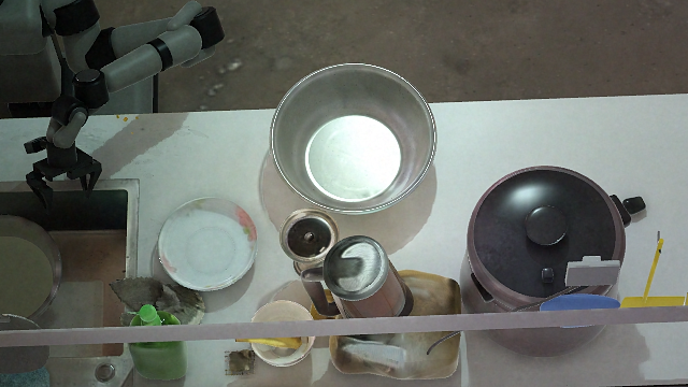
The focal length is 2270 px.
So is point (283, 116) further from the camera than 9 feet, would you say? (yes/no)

yes

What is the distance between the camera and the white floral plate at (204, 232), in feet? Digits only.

14.7

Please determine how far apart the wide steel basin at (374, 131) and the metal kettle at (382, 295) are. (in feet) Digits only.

1.7

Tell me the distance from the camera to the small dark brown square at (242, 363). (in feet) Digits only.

14.4

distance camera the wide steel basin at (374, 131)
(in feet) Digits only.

15.0

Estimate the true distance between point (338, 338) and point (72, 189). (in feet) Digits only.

2.1

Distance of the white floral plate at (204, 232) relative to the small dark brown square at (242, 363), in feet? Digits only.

0.9

